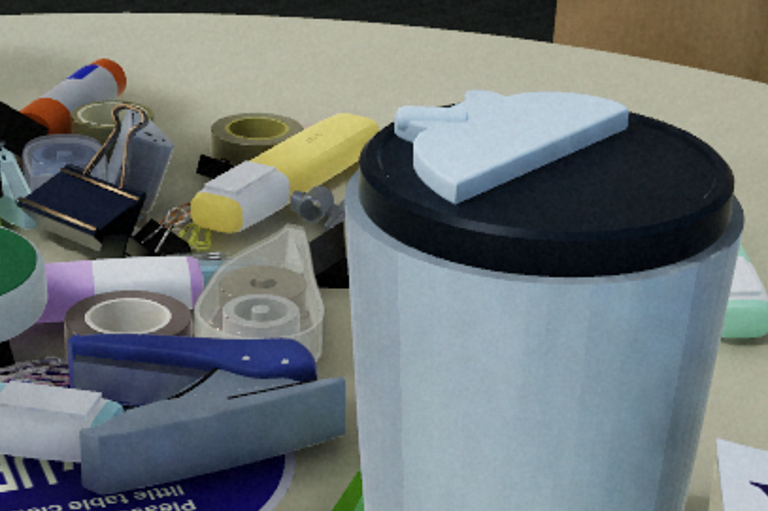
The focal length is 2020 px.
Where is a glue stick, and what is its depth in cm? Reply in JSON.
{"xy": [97, 82], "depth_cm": 84.8}
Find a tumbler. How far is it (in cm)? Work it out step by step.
Position in the image: (555, 415)
Edges: (358, 442), (694, 466)
Size in pixels = √((694 − 358)² + (466 − 442)²) = 337 px
Physical size ≈ 7.8 cm
Depth = focal length × physical size / size in pixels = 2020 × 7.8 / 337 = 46.8 cm
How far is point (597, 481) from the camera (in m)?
0.451
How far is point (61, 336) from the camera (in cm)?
67.5
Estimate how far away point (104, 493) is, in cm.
58.3
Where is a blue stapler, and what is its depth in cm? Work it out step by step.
Position in the image: (176, 440)
Edges: (120, 413), (345, 413)
Size in pixels = 345 − 120 = 225 px
Physical size ≈ 6.9 cm
Depth = focal length × physical size / size in pixels = 2020 × 6.9 / 225 = 61.9 cm
